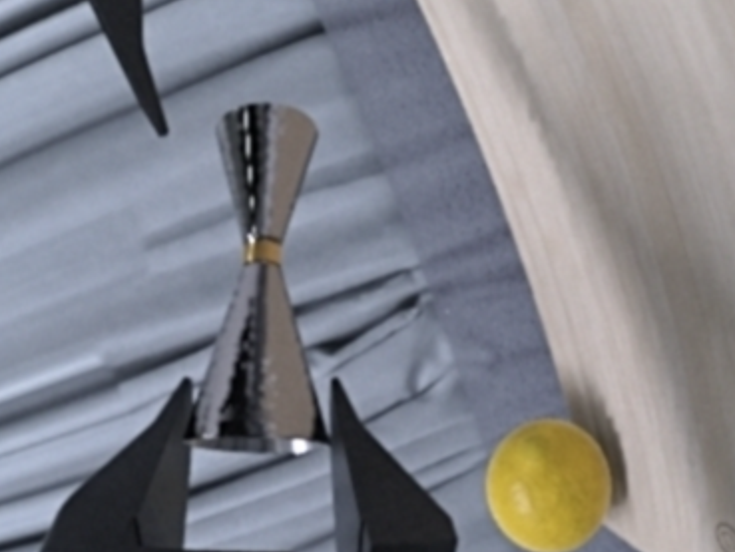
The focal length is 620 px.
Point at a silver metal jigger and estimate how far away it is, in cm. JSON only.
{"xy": [265, 353], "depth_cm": 18.0}
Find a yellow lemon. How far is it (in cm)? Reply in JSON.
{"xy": [554, 469], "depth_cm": 25.8}
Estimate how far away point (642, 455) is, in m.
0.244
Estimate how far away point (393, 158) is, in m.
0.593
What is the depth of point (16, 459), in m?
0.642
